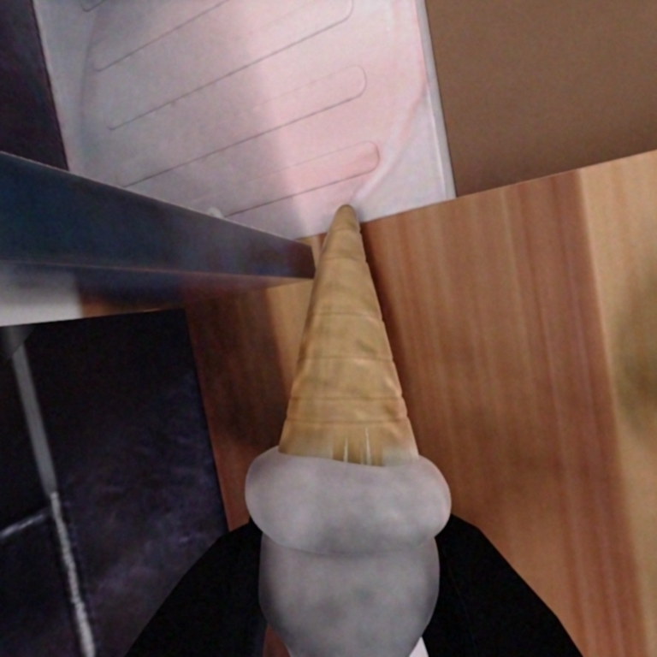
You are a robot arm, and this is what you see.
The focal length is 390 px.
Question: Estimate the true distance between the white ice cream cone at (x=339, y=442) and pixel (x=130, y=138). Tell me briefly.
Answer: Somewhere around 11.4 cm.

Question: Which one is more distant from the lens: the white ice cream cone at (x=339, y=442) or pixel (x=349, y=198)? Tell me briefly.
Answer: Pixel (x=349, y=198) is the farther one.

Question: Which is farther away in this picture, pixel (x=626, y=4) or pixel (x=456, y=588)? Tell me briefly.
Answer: Farther: pixel (x=626, y=4)

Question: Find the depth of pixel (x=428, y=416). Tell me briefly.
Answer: Approximately 9.8 cm.

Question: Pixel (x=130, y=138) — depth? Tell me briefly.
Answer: That's 12.1 cm.

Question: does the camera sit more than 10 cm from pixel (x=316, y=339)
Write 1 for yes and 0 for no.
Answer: 0

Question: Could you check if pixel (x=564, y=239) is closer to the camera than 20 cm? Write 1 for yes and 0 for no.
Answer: 1

